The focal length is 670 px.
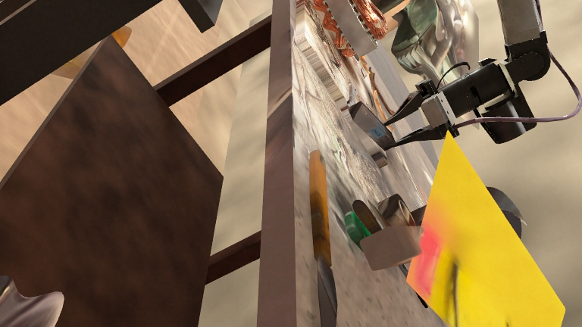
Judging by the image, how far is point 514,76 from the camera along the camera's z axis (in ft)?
3.421

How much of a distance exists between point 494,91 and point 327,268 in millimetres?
680

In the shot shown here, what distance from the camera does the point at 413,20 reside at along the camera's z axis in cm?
128.9

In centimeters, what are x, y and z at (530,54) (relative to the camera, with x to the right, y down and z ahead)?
(37.2, -16.9, 103.2)

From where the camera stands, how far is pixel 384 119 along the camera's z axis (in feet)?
4.035

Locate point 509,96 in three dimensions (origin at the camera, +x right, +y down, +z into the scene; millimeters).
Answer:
(353, -108, 1074)

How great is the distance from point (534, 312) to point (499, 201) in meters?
0.587

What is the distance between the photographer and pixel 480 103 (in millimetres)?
1087

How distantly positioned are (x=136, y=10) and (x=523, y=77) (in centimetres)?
68.9

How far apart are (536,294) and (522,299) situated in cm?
1.5

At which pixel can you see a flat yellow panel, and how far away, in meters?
(475,231), 0.640 meters

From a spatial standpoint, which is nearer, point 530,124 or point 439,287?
point 439,287

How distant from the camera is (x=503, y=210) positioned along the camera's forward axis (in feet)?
3.883

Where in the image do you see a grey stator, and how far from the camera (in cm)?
(367, 26), 97.9 cm

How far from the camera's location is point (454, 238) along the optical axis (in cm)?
64.2

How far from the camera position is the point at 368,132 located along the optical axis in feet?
2.920

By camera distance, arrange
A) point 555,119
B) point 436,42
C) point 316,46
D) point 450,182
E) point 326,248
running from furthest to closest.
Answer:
point 436,42 → point 555,119 → point 316,46 → point 450,182 → point 326,248

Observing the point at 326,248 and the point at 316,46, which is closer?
the point at 326,248

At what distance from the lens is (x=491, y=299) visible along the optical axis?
65.0cm
